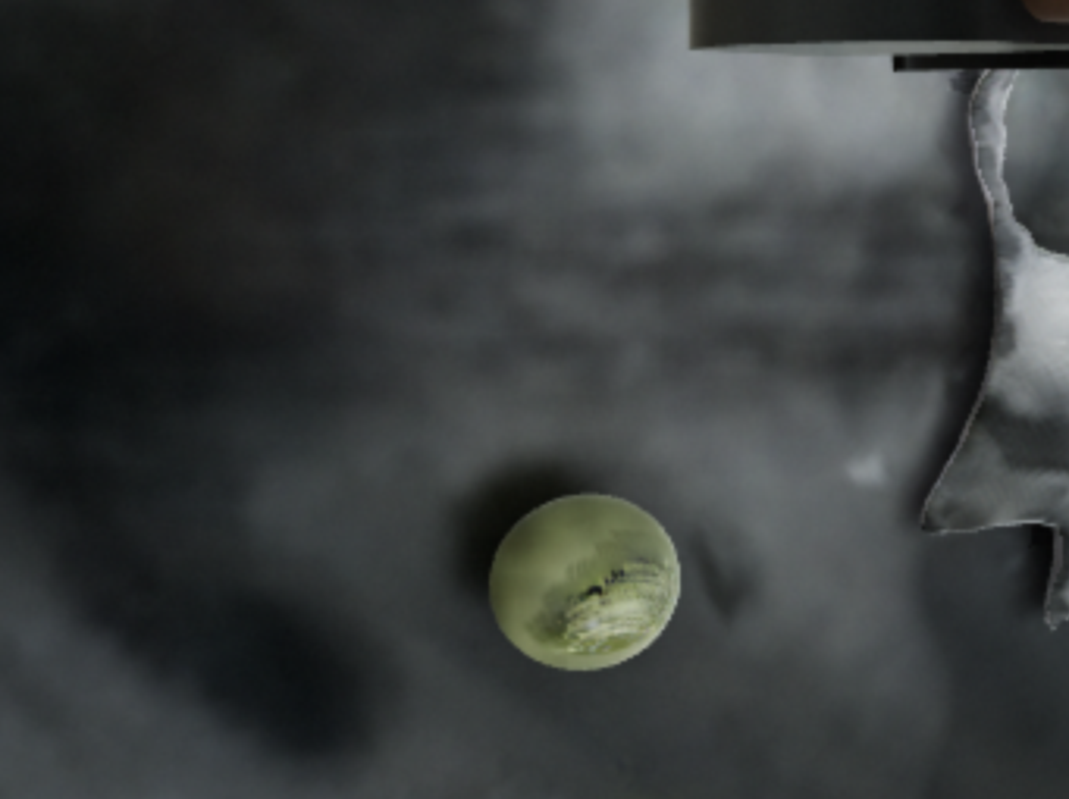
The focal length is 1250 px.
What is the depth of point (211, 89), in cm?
11.4
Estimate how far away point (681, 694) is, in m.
0.14
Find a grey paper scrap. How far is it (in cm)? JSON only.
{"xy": [1061, 415], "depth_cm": 15.3}
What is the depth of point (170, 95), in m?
0.11
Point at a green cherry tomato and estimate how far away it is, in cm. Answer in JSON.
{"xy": [584, 590], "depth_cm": 11.7}
